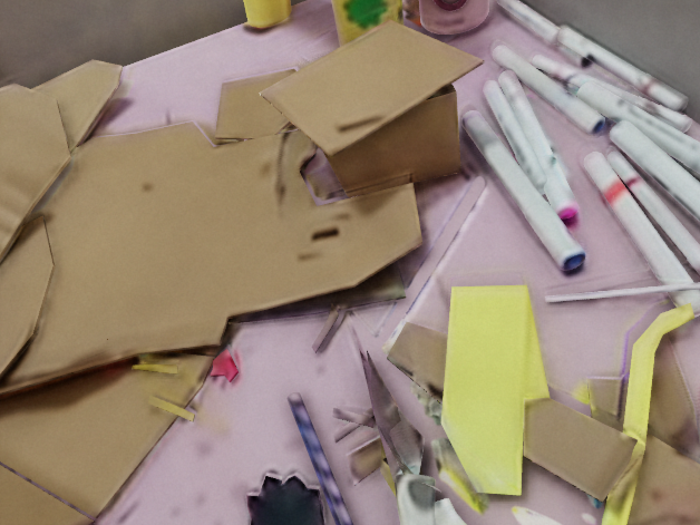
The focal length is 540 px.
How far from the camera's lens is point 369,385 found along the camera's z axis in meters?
0.29

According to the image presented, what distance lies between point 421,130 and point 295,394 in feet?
0.61

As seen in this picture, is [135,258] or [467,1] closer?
[135,258]

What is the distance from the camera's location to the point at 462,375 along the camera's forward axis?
286mm

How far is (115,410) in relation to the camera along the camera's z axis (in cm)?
31.7

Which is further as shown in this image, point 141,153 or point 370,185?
point 141,153

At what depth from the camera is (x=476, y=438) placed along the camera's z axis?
0.27 meters

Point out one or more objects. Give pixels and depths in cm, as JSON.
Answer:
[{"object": "yellow paper strips", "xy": [504, 350], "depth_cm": 28.9}, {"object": "large cardboard sheet", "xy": [159, 211], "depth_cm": 40.9}, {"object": "cardboard scraps", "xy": [596, 467], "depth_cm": 24.7}, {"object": "white marker", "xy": [523, 114], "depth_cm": 39.4}, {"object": "small brown cardboard box", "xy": [376, 112], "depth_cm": 32.7}, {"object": "blue stick", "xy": [326, 480], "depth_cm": 27.0}]

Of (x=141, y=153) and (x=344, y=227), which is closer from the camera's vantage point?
(x=344, y=227)

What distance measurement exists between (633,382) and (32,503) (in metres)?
0.32

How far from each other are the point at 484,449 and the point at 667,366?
0.355 ft

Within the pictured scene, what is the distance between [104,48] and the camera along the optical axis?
618 mm

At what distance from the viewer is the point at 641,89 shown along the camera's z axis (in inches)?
15.61

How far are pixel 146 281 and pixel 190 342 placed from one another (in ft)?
0.21

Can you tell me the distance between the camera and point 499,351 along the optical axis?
0.29 meters

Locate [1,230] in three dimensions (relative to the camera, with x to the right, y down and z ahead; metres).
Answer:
(-0.267, -0.025, 0.411)

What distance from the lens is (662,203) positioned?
328 mm

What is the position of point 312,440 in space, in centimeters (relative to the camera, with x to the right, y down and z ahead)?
(-2.0, 9.4, 28.3)
